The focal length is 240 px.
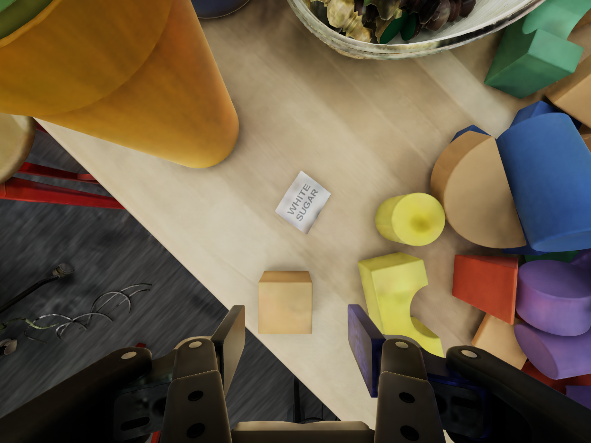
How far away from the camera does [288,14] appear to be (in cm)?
19.3

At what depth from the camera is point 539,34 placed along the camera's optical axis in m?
0.16

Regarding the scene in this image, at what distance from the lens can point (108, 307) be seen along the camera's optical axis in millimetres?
1154

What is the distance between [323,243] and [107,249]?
1.34 metres

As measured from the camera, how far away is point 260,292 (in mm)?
162

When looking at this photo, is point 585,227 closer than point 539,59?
Yes

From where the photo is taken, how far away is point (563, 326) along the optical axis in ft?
0.49

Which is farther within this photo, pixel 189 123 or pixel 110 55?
pixel 189 123

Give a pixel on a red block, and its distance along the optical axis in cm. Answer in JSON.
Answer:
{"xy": [489, 274], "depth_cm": 16.5}

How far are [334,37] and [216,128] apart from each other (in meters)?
0.09

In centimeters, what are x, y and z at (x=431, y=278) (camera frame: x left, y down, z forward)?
(-11.5, 4.8, 20.2)

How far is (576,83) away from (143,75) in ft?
0.86

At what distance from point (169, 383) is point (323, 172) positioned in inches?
6.56

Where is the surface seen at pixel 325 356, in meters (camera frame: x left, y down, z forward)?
(-0.025, 0.114, 0.201)

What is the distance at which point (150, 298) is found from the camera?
45.62 inches

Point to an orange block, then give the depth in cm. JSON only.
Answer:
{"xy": [289, 314], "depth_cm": 16.3}

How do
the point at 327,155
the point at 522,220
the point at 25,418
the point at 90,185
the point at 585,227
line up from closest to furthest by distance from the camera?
the point at 25,418, the point at 585,227, the point at 522,220, the point at 327,155, the point at 90,185

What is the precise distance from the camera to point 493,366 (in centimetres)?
6.8

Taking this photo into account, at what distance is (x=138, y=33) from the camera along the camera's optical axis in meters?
0.06
